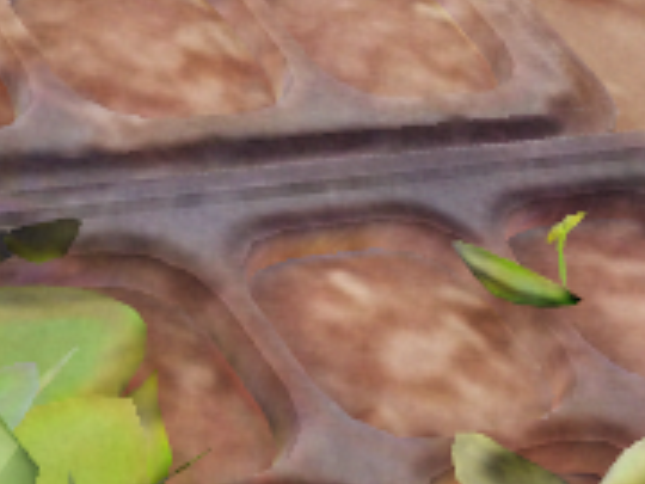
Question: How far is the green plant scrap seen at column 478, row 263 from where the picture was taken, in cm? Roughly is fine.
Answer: 26

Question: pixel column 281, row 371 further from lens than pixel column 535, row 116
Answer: no

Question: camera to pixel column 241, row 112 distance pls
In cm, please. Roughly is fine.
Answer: 29

